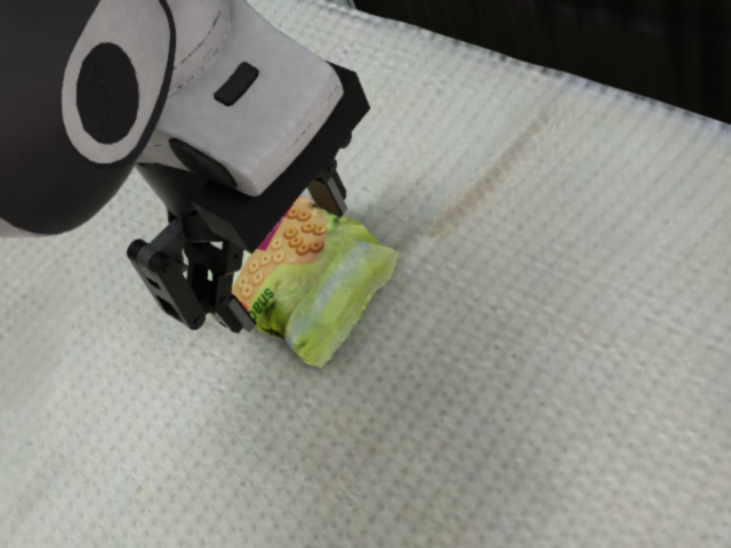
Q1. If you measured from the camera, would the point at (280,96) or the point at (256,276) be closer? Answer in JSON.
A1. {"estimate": "point at (280,96)"}

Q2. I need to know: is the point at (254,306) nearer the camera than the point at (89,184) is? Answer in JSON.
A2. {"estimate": false}

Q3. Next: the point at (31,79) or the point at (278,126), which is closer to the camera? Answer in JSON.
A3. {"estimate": "point at (31,79)"}

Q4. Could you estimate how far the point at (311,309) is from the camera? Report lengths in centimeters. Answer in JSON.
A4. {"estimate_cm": 54.8}

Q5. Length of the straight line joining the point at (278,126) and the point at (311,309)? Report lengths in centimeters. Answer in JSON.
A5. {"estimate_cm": 18.7}

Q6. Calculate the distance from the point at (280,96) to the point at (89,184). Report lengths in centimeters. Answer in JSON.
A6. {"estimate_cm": 10.7}

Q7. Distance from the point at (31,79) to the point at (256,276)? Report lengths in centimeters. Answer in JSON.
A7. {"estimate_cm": 31.3}

